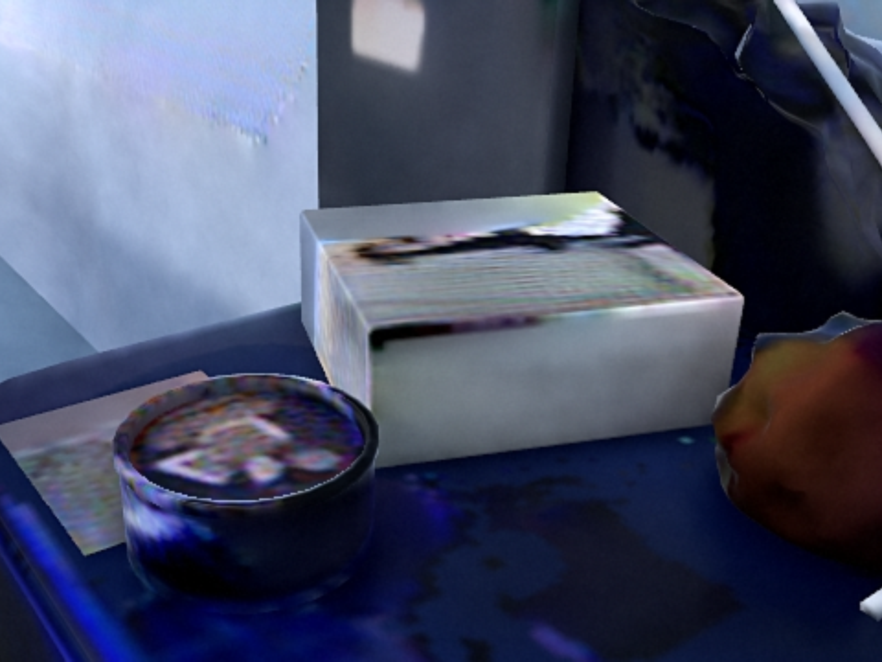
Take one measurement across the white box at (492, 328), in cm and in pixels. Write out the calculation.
True span ≈ 14.3 cm
Opposite edges: (310, 340), (742, 313)
Span in the image = √((742 - 310)² + (340 - 313)²) = 433 px
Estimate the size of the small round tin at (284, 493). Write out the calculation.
True span ≈ 6.3 cm
Opposite edges: (121, 493), (374, 493)
Span in the image = 374 - 121 = 253 px
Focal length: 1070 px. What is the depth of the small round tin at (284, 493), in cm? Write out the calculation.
Depth = focal length × true span / span in the image = 1070 × 6.3 / 253 = 26.6 cm
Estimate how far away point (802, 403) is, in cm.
28.5
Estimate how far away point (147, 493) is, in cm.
25.4
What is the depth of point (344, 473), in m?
0.263
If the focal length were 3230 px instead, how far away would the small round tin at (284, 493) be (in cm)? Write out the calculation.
Depth = focal length × true span / span in the image = 3230 × 6.3 / 253 = 80.4 cm
